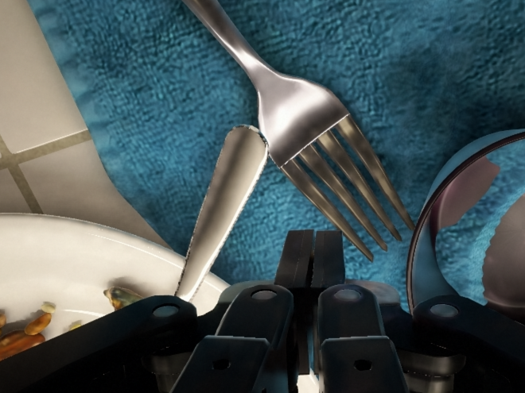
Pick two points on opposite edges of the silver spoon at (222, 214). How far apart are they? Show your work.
Actual span ≈ 1.2 cm
Edges: (201, 207), (237, 219)
Apparent span = √((237 - 201)² + (219 - 207)²) = 38 px
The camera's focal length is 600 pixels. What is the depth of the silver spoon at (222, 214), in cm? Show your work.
Distance = focal length × actual span / apparent span = 600 × 1.2 / 38 = 18.9 cm
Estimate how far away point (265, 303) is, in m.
0.114
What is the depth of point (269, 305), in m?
0.114
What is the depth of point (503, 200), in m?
0.204
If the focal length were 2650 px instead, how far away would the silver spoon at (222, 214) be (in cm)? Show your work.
Distance = focal length × actual span / apparent span = 2650 × 1.2 / 38 = 83.7 cm
